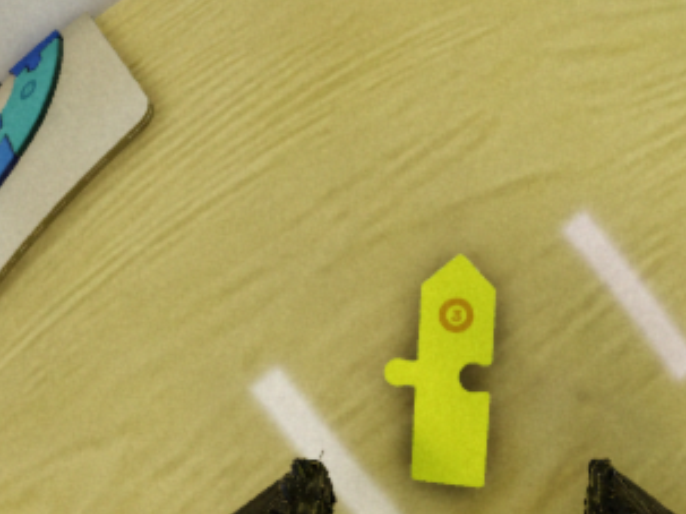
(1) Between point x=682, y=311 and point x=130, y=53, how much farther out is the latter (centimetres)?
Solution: About 7.0 centimetres.
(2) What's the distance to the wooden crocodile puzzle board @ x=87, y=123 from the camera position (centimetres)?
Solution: About 19.0 centimetres.
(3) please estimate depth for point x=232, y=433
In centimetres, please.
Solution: About 15.1 centimetres.
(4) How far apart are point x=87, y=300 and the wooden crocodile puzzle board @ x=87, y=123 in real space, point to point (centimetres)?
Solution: About 7.2 centimetres.
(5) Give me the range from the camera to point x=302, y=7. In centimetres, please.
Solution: About 19.3 centimetres.
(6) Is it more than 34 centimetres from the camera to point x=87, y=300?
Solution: Nope.
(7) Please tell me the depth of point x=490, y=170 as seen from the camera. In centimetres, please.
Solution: About 15.9 centimetres.
